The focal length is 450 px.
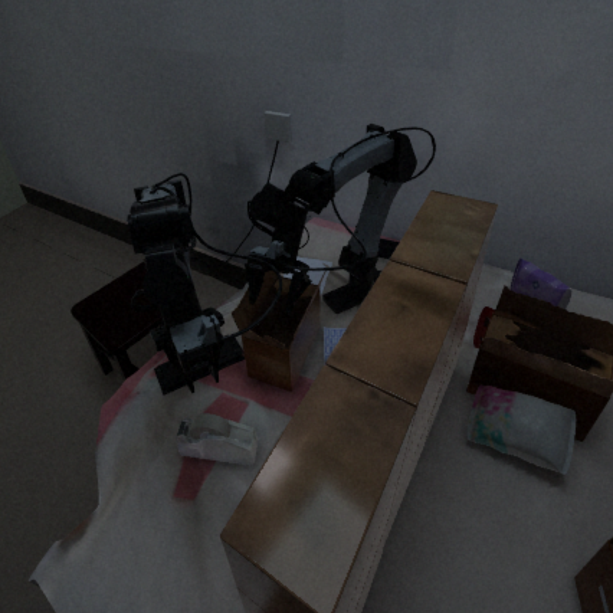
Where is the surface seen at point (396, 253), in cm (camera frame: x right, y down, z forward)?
(12.8, -8.4, 70.0)

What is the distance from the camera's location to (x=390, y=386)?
54.6 centimetres

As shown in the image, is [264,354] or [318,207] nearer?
[318,207]

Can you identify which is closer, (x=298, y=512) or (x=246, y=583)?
(x=298, y=512)

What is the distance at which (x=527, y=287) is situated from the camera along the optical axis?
117.2 centimetres

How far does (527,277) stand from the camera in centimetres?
116.2

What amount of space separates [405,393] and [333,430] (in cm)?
9.3

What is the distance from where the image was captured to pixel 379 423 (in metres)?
0.513

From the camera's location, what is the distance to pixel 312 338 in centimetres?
111.9

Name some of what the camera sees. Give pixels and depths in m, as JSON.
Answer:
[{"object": "white tape dispenser", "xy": [243, 441], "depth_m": 0.949}]

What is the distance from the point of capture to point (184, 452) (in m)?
0.927

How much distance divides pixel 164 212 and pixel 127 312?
935 mm

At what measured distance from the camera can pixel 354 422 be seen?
0.514 metres

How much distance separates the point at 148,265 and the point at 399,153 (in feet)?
2.080

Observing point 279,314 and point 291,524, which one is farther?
point 279,314

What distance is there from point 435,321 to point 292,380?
1.572ft

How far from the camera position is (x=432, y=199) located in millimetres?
799

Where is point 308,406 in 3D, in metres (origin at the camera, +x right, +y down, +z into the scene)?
(-0.004, 0.104, 0.525)
